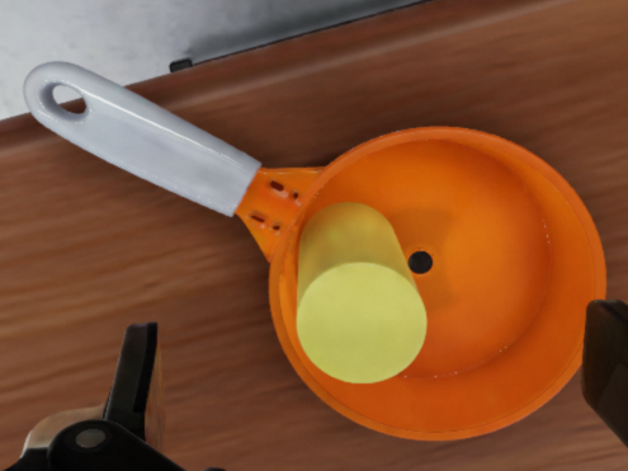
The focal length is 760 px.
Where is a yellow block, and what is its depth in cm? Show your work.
Pixel: (349, 320)
Edges: (296, 292), (418, 292)
Apparent span = 418 − 296 = 122 px
Real span ≈ 2.8 cm
Distance = focal length × real span ÷ apparent span = 760 × 2.8 ÷ 122 = 17.4 cm
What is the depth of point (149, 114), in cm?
19.5
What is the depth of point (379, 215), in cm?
22.5
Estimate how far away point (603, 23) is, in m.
0.222
